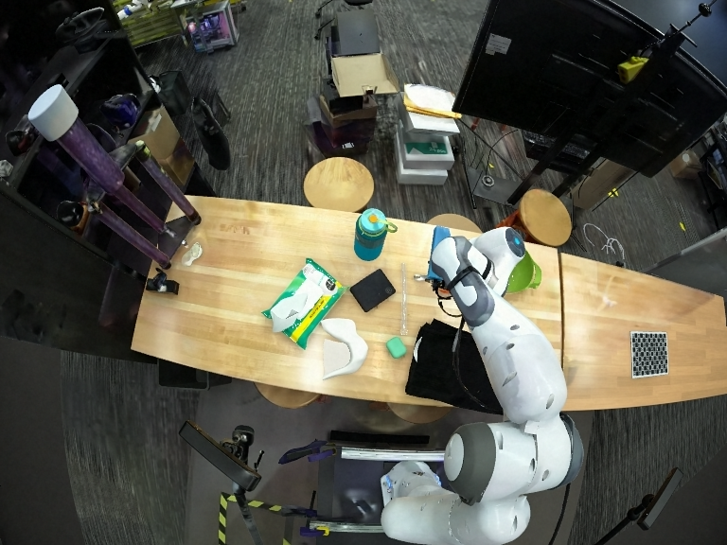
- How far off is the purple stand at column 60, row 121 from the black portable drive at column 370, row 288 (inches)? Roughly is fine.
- 36 inches
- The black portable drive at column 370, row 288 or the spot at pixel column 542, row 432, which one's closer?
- the spot at pixel column 542, row 432
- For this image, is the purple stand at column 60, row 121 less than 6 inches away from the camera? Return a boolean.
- false
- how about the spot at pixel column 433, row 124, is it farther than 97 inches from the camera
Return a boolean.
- false
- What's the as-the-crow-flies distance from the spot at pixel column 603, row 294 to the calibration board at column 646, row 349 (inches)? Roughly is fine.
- 14 inches
